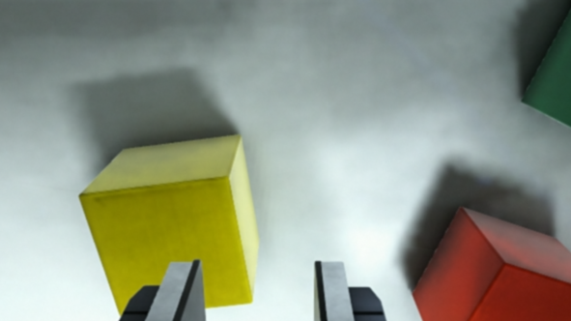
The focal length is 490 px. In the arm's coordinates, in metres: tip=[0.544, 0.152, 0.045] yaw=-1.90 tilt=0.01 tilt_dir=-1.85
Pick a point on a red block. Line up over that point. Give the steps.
Red block: at (501, 312)
Where the gripper would land: (270, 159)
Offset right in the image ≈ 0.085 m
Offset up in the image ≈ -0.042 m
Image right, in the arm's axes = (cos(yaw), sin(yaw)) = (cos(-1.90), sin(-1.90)) = (-0.323, -0.946)
Image up, in the arm's axes = (-sin(yaw), cos(yaw)) = (0.946, -0.323)
Move = offset right × image right + offset up × image up = 0.085 × (-0.323, -0.946) + (-0.042) × (0.946, -0.323) = (-0.067, -0.067) m
Target = tip + move = (0.544, 0.152) + (-0.067, -0.067) = (0.477, 0.085) m
Length of the move = √((-0.067)² + (-0.067)²) = 0.095 m
Lined up before moving (within 0.02 m)? 0.095 ≥ 0.02, so no
